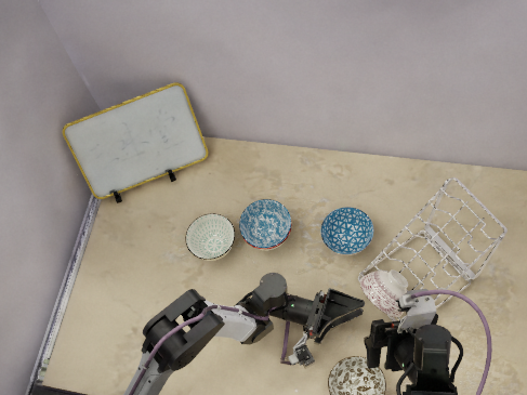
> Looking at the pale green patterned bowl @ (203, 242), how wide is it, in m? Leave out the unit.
0.11
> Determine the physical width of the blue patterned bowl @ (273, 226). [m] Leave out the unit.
0.12
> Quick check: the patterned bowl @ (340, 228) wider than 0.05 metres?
Yes.
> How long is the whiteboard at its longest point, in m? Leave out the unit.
0.31
